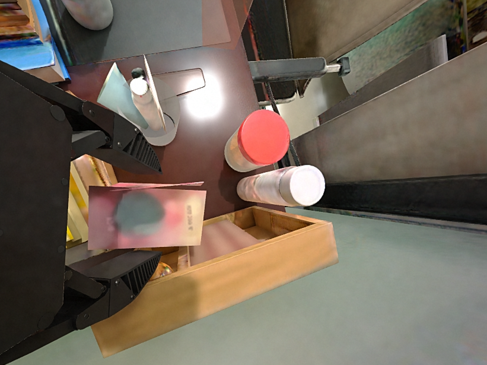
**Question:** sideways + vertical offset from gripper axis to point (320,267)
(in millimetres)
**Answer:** 158mm to the right / 52mm down.

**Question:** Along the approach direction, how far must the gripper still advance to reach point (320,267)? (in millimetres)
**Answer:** Approx. 18mm.

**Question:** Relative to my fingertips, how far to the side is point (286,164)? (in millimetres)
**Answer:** 187mm to the right.

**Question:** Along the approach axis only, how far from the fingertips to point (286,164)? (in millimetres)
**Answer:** Approx. 349mm.

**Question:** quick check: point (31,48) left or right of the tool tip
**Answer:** Left.

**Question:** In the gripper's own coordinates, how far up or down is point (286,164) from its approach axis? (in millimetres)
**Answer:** 130mm up.

